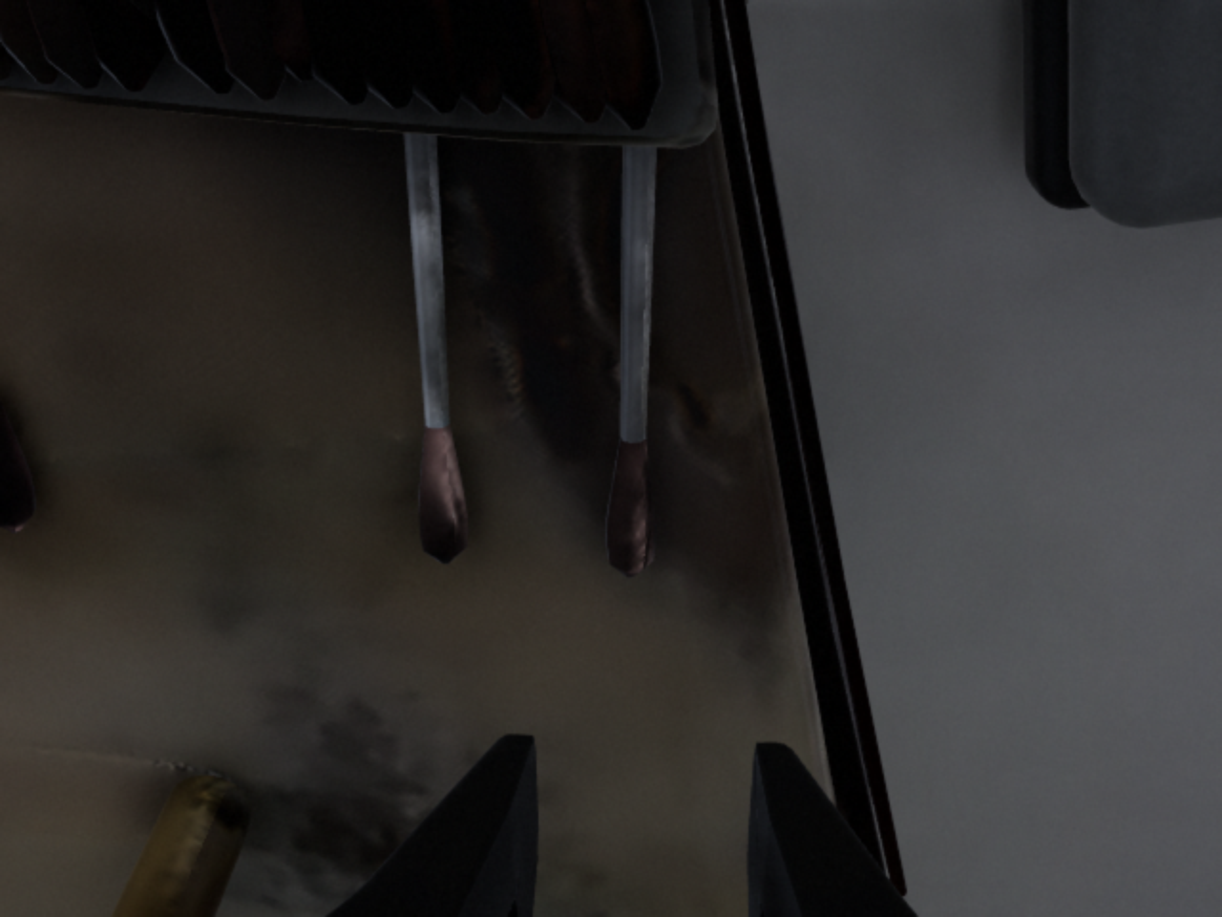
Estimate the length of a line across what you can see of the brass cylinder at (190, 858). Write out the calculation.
Actual size ≈ 1.2 cm
Opposite edges: (149, 838), (230, 877)
Size in pixels = √((230 - 149)² + (877 - 838)²) = 90 px
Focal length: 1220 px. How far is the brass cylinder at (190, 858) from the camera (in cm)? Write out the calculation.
Distance = focal length · actual size / size in pixels = 1220 · 1.2 / 90 = 16.3 cm
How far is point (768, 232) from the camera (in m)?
0.174
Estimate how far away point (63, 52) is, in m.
0.105
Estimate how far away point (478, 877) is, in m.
0.083
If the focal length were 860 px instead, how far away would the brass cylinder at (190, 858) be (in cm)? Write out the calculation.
Distance = focal length · actual size / size in pixels = 860 · 1.2 / 90 = 11.5 cm
